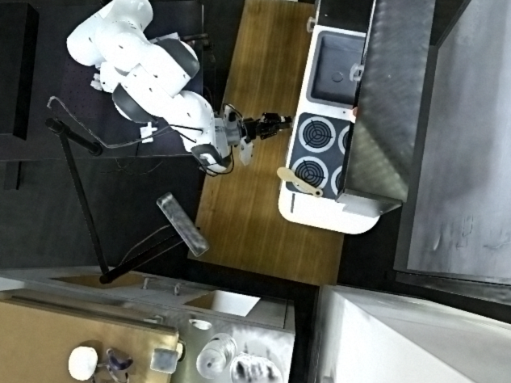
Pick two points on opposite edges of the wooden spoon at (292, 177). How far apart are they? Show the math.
Real size ~ 16.0 cm
Opposite edges: (277, 169), (322, 193)
Size in the image = sqrt((322 - 277)**2 + (193 - 169)**2) = 51 px
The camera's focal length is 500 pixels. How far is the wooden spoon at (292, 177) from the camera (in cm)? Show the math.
Distance from the camera = focal length * real size / size in the image = 500 * 16.0 / 51 = 156.9 cm
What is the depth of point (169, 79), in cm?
112.0
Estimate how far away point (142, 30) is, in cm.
135.2
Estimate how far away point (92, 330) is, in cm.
105.3
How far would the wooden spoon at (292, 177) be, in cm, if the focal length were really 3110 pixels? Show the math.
Distance from the camera = focal length * real size / size in the image = 3110 * 16.0 / 51 = 975.7 cm
